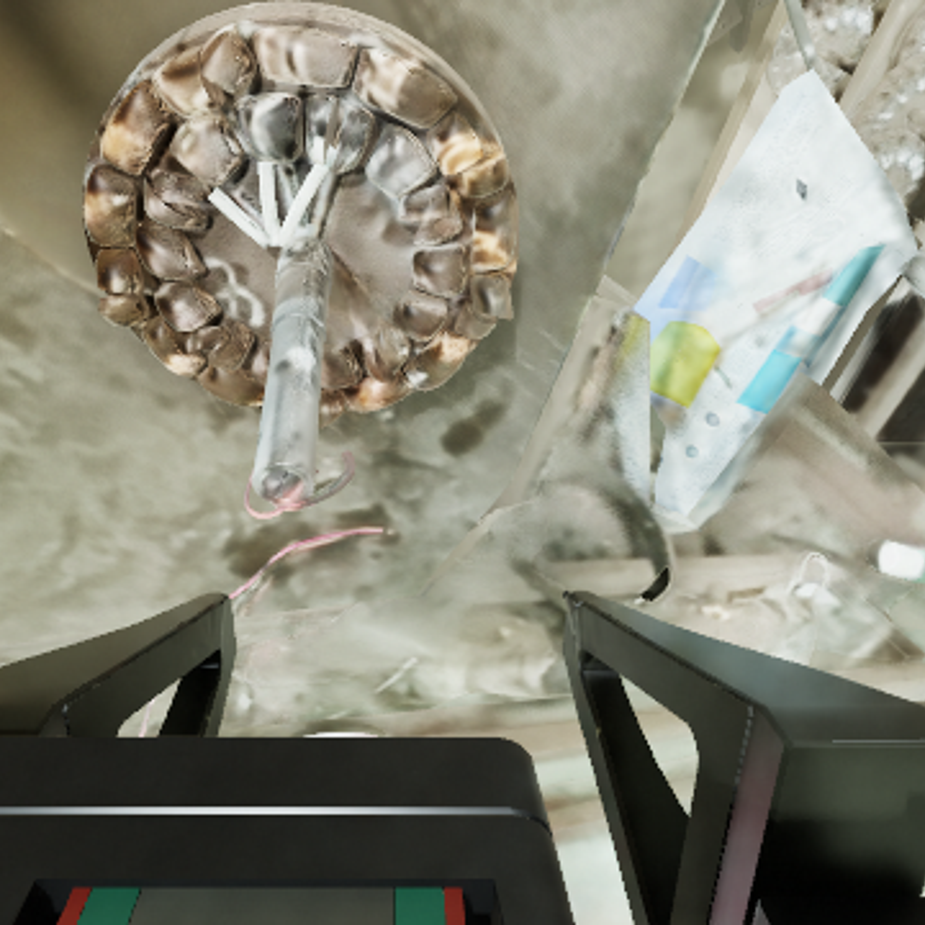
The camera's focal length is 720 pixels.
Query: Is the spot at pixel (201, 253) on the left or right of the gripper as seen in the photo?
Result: Left.
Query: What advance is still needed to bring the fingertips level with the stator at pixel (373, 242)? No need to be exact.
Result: 12 cm.
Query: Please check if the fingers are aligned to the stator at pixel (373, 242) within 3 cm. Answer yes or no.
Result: No.
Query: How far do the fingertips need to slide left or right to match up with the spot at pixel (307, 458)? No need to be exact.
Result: Left by 2 cm.
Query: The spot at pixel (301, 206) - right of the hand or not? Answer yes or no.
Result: No.
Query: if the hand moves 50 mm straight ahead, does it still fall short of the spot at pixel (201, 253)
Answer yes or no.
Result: Yes.
